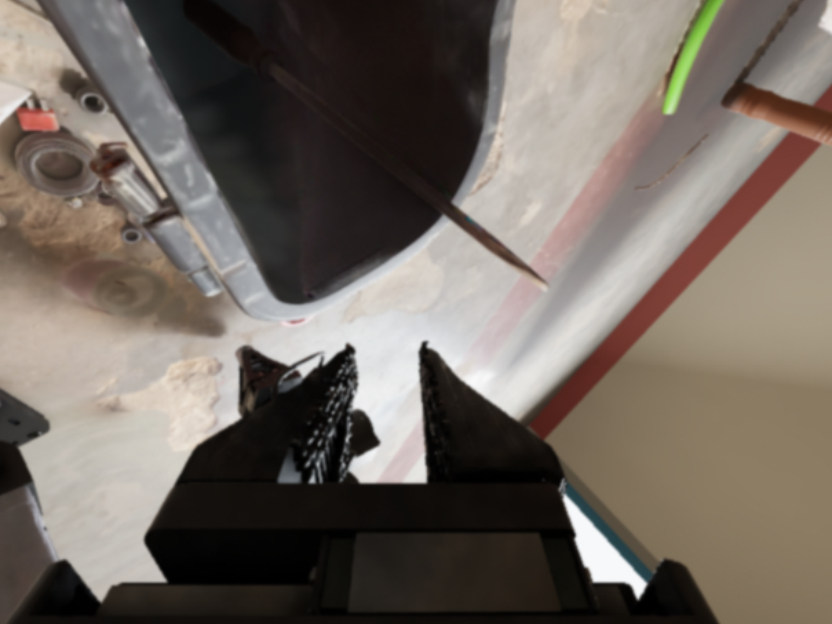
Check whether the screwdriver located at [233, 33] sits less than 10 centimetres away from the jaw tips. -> no
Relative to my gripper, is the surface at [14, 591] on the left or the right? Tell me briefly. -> Confirmed: left.
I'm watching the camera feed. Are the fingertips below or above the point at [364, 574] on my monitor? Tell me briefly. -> In the picture, the fingertips are above the point at [364, 574].
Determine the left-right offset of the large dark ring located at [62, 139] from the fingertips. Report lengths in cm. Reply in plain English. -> Roughly 28.3 centimetres left for the large dark ring located at [62, 139].
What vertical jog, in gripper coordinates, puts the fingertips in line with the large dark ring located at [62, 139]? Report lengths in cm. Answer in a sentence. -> The gripper's vertical error to the large dark ring located at [62, 139], expressed in its own frame, is 4.8 centimetres up.
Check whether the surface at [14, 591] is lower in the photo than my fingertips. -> Yes.
